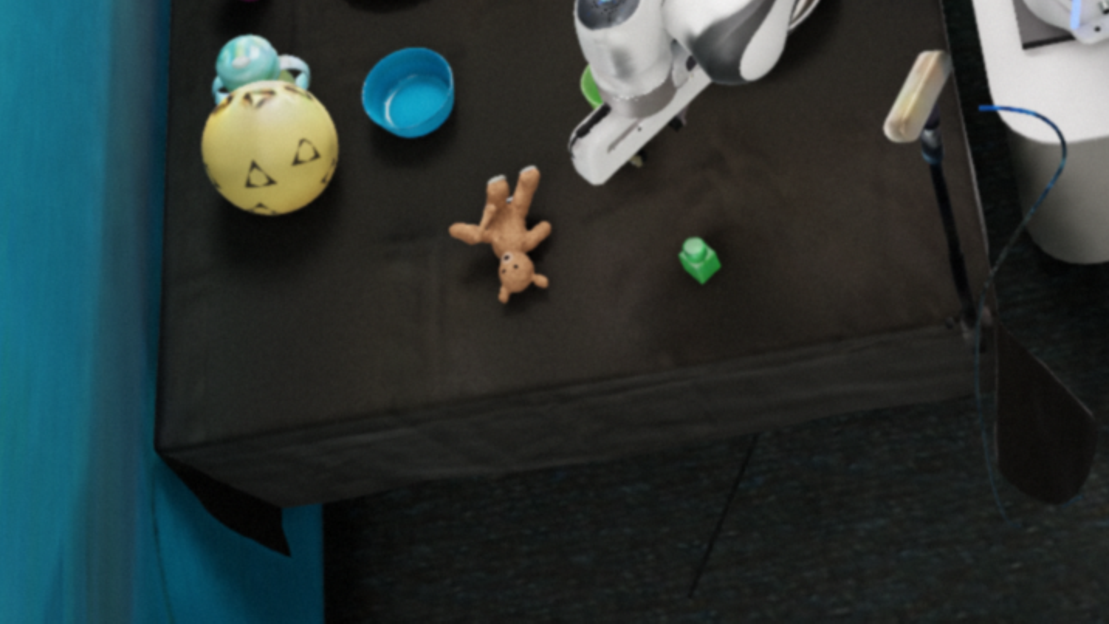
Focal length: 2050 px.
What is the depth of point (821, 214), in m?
2.358
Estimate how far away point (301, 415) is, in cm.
237.8
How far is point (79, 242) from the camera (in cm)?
218.1
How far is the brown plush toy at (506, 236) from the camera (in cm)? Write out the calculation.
True size ≈ 12.6 cm
Endpoints: (487, 185), (526, 286)
Size in the image = √((526 - 487)² + (286 - 185)²) = 108 px
Distance from the camera = focal length × true size / size in the image = 2050 × 12.6 / 108 = 239.2 cm
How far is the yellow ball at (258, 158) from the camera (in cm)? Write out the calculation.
True size ≈ 16.0 cm
Endpoints: (223, 195), (317, 100)
Size in the image = √((317 - 223)² + (195 - 100)²) = 134 px
Distance from the camera = focal length × true size / size in the image = 2050 × 16.0 / 134 = 244.8 cm
